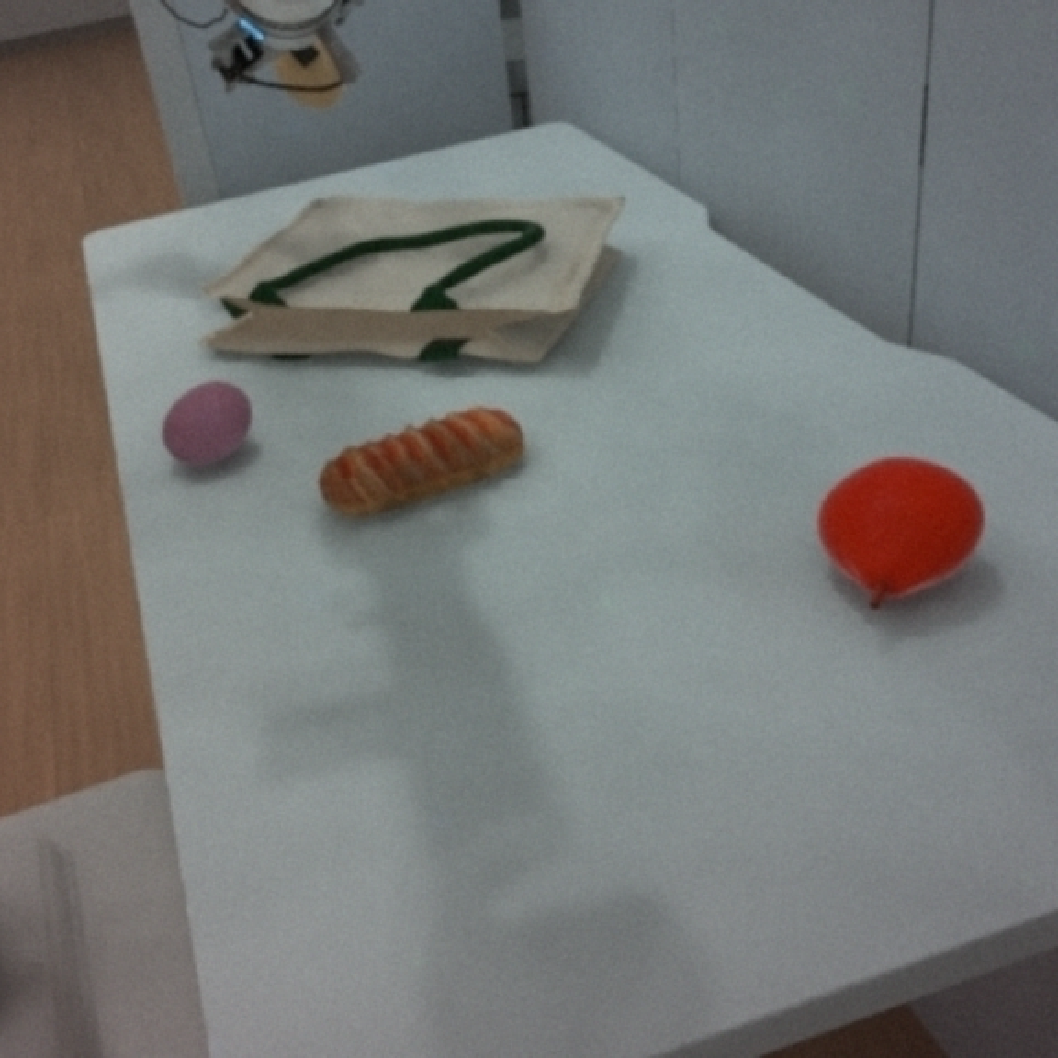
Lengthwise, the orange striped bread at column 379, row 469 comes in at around 14.6 centimetres.
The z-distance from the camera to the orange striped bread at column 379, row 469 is 83.7 centimetres.
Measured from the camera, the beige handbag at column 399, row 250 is 109.6 centimetres away.
